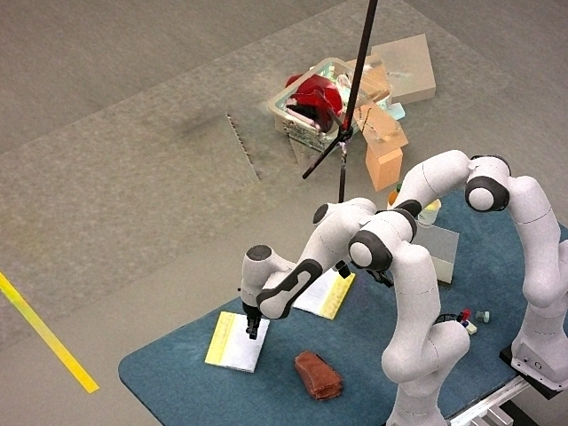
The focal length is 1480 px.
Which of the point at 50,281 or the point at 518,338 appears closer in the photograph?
the point at 518,338

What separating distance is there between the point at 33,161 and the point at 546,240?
2.605 meters

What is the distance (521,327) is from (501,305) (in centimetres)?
22.2

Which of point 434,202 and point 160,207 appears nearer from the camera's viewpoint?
point 434,202

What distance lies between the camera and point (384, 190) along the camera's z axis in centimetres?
597.0

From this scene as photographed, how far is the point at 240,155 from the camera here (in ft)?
19.900

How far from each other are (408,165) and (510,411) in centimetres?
133.4

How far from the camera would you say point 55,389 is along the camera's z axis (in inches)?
201.04

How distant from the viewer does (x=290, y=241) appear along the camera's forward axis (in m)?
5.716

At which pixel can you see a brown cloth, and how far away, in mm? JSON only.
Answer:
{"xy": [320, 387], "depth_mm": 4206}

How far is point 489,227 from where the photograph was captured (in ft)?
15.621

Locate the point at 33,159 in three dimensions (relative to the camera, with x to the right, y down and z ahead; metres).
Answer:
(-1.013, -0.217, 5.964)

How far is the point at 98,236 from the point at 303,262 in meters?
1.930

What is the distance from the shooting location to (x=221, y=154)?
19.888ft

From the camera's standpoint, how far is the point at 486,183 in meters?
3.957

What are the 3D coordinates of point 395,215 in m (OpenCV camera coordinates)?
(0.287, 0.006, 3.810)

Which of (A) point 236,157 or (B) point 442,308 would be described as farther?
(A) point 236,157

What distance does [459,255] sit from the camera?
4659 mm
